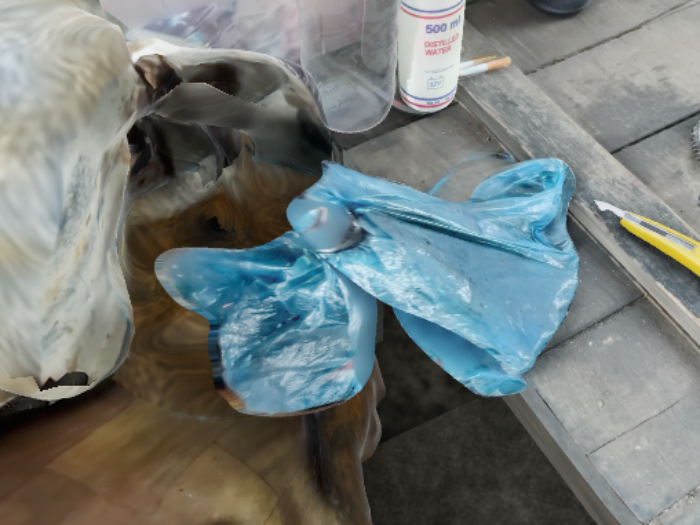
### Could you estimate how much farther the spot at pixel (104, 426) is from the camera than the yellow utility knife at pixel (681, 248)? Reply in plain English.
Behind the yellow utility knife at pixel (681, 248), at a greater camera distance, sits the spot at pixel (104, 426), by 8.9 centimetres.

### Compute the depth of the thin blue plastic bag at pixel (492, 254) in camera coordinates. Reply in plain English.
In camera coordinates, the thin blue plastic bag at pixel (492, 254) has a depth of 56.5 centimetres.

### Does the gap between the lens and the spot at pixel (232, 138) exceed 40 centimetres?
yes

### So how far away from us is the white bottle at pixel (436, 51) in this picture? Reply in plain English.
The z-distance from the camera to the white bottle at pixel (436, 51) is 63.4 centimetres.

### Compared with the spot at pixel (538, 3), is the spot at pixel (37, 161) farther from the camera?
no

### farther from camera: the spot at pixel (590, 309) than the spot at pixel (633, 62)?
no

